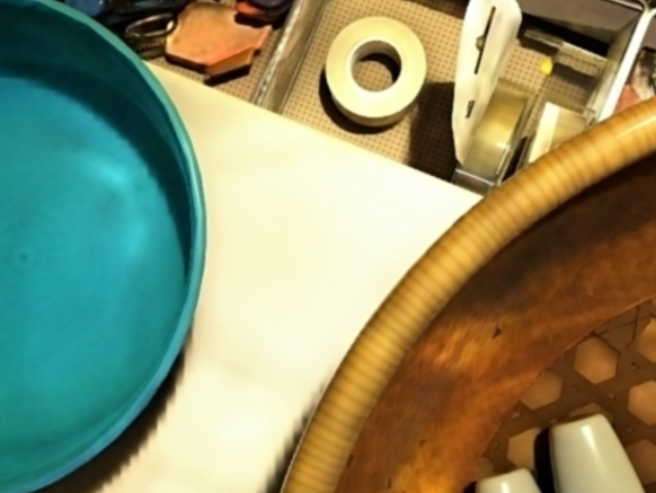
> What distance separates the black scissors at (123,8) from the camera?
approximately 417 mm
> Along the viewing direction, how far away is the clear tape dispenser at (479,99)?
approximately 345 mm
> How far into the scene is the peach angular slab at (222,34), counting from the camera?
approximately 424 mm
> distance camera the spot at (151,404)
approximately 208 mm
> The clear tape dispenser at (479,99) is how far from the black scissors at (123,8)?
approximately 195 mm
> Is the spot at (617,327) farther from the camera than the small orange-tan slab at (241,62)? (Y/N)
N
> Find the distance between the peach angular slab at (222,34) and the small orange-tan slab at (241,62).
approximately 20 mm
